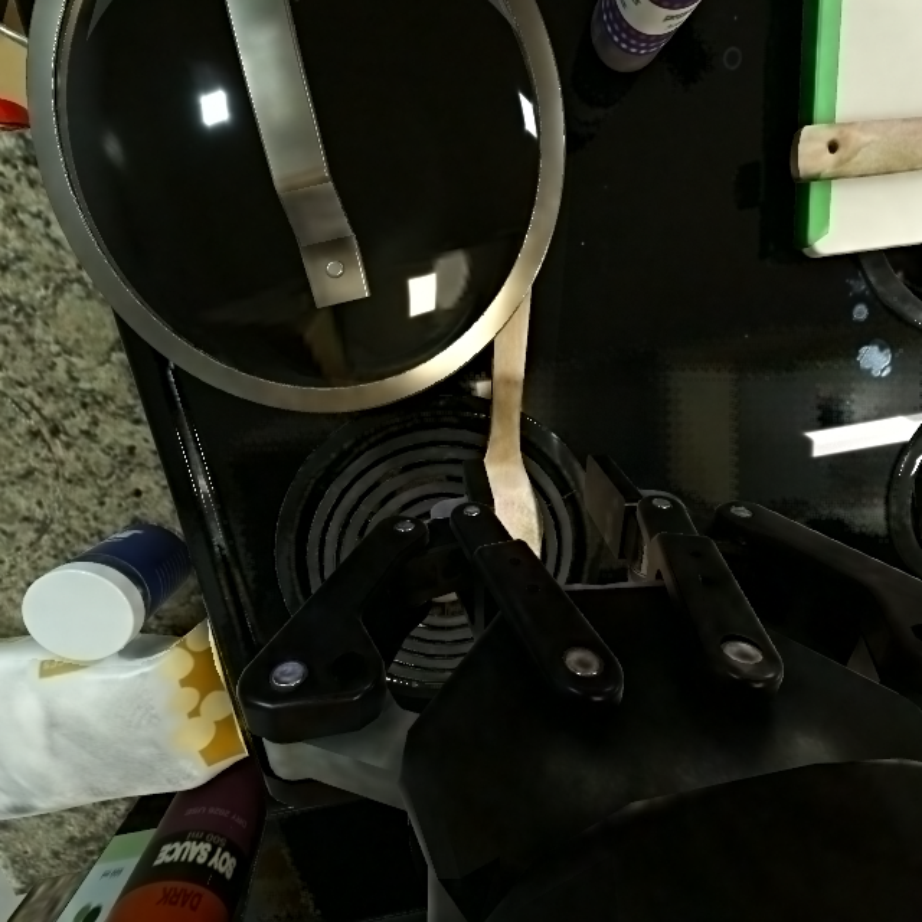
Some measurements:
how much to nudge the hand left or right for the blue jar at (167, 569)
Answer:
9.4 inches to the left.
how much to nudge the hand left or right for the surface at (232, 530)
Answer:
7.1 inches to the left.
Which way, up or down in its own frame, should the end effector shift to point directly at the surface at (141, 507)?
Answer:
Down.
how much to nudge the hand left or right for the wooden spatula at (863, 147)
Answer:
8.6 inches to the right.
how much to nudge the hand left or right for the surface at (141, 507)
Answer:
10.7 inches to the left.
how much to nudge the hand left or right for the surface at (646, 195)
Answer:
3.9 inches to the right.
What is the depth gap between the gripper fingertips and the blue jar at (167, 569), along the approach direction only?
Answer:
5.1 inches.
